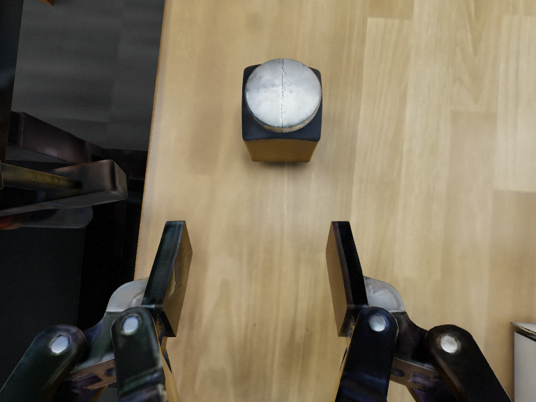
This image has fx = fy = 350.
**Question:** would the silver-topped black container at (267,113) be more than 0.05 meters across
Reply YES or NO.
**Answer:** NO

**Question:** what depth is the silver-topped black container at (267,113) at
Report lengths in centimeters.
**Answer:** 14.1

